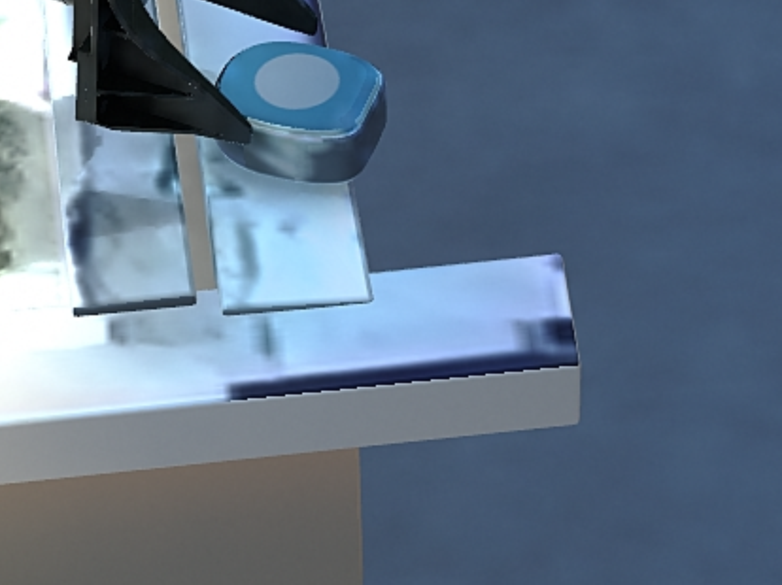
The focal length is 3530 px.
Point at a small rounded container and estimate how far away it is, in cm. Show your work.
Position in the image: (323, 142)
Edges: (285, 181), (312, 45)
Size in pixels = sqrt((312 - 285)^2 + (181 - 45)^2) = 139 px
True size ≈ 7.4 cm
Depth = focal length * true size / size in pixels = 3530 * 7.4 / 139 = 187.9 cm
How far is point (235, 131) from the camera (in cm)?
176.1
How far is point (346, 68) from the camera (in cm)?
180.2
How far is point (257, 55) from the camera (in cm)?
181.3
